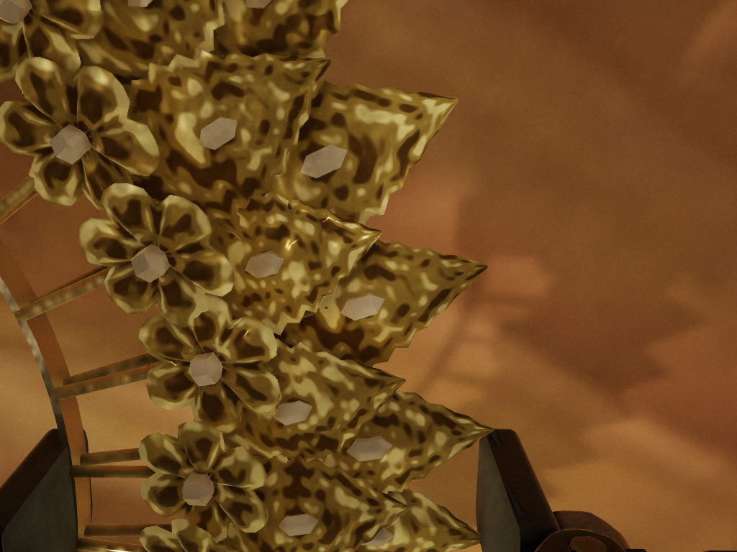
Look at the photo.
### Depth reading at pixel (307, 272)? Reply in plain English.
Pixel (307, 272) sits 13.4 centimetres from the camera.

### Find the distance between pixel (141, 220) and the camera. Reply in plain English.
The range from the camera to pixel (141, 220) is 12.0 centimetres.

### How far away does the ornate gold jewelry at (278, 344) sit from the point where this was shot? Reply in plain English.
The ornate gold jewelry at (278, 344) has a depth from the camera of 13.8 centimetres.

